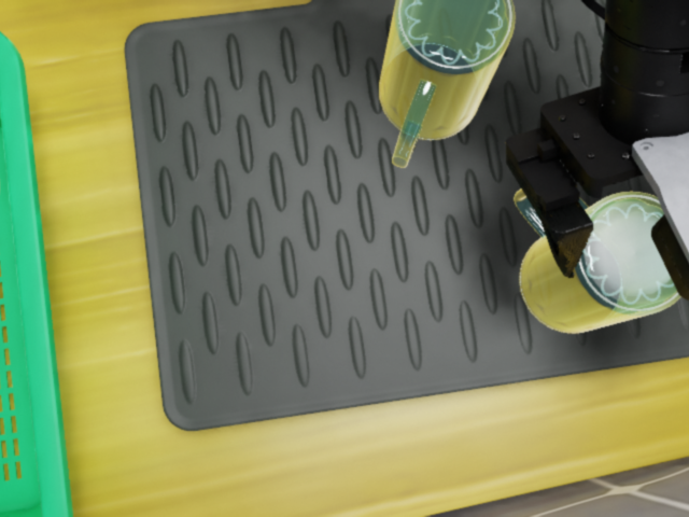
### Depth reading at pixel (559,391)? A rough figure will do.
Somewhere near 61 centimetres.

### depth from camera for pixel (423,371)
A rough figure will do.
61 centimetres.

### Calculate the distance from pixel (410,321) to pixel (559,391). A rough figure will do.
My estimate is 12 centimetres.

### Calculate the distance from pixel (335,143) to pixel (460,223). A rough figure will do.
About 11 centimetres apart.

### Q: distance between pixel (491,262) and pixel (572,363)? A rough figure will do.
The distance is about 9 centimetres.

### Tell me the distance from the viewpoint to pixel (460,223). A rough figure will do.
I'd say 62 centimetres.

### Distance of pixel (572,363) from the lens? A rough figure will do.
Its depth is about 61 centimetres.

